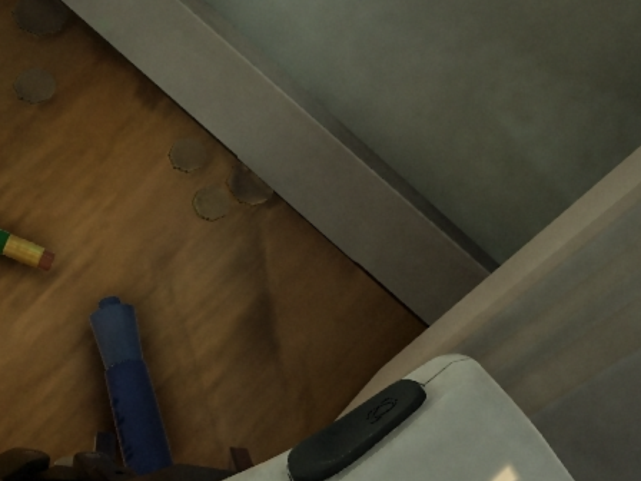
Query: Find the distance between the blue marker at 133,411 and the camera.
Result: About 0.438 m.
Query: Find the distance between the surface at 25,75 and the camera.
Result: About 0.505 m.
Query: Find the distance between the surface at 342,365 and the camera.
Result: About 0.500 m.
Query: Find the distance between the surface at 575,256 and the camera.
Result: About 0.296 m.
